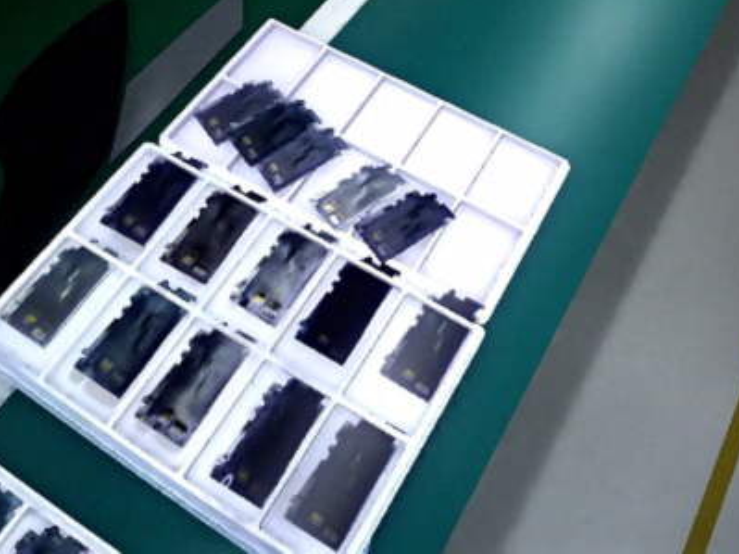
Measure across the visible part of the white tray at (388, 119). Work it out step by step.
Real size ≈ 41.2 cm
Edges: (213, 78), (528, 244)
Apparent size = √((528 - 213)² + (244 - 78)²) = 356 px
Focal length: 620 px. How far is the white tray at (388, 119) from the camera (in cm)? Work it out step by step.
Depth = focal length · real size / apparent size = 620 · 41.2 / 356 = 71.8 cm
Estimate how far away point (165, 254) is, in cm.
62.0
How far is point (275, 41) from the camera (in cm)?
76.1
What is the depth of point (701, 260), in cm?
153.3
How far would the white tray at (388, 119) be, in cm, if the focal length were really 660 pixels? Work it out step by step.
Depth = focal length · real size / apparent size = 660 · 41.2 / 356 = 76.4 cm
